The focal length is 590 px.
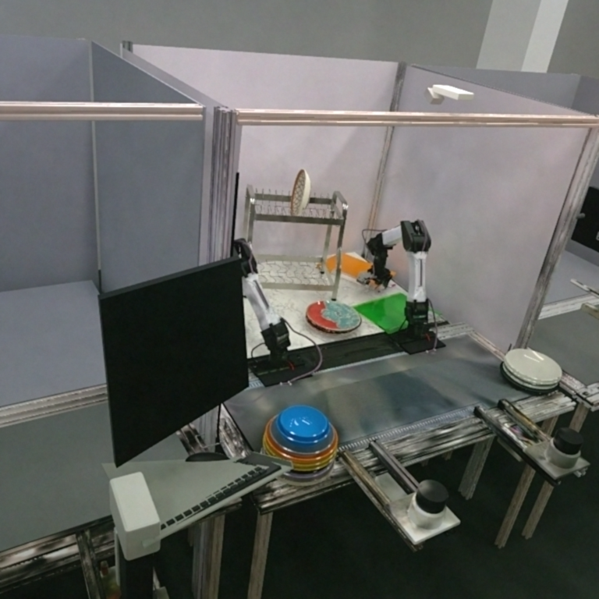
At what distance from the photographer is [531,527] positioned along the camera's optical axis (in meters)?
2.483

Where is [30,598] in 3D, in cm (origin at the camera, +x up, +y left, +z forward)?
(-102.6, 92.2, 202.9)

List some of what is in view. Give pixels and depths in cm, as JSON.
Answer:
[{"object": "white petal pattern plate", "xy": [297, 196], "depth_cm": 253.3}, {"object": "silver metal dish rack", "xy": [327, 221], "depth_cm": 239.8}, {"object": "red teal flower plate", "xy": [324, 314], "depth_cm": 238.6}]

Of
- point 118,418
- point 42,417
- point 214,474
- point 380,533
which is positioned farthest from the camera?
point 380,533

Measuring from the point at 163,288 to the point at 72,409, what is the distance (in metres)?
0.867

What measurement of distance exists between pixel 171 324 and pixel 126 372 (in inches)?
4.72

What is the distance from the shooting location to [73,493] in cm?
148.6

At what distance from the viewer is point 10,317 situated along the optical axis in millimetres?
2138

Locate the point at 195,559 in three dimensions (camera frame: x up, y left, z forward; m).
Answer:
(-0.883, 0.354, 2.009)

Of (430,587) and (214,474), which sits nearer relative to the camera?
(214,474)

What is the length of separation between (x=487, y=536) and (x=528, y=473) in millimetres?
428

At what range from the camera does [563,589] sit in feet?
7.629

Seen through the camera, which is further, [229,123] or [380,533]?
[380,533]

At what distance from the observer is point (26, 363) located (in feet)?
6.295

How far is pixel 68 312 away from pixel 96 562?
1140 millimetres

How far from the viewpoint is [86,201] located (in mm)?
2316

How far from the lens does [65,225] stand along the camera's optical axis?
231.7 centimetres

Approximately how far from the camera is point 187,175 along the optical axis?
1.485m
